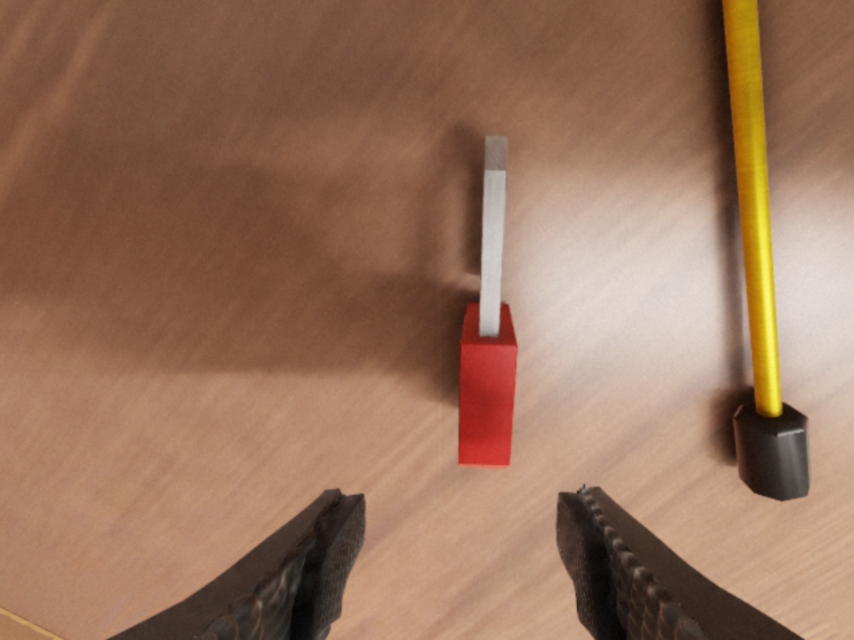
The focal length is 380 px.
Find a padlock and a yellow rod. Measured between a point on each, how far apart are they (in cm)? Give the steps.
Padlock: at (491, 366), depth ≈ 10.7 cm
Yellow rod: at (764, 443), depth ≈ 14.1 cm
Difference in the image plane ≈ 10.7 cm
Depth difference = 14.1 − 10.7 = 3.4 cm
Distance = √(difference in the image plane² + depth difference²) = √(10.7² + 3.4²) = 11.2 cm
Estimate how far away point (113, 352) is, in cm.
15.3
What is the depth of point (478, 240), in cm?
13.8
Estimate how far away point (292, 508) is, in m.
0.18
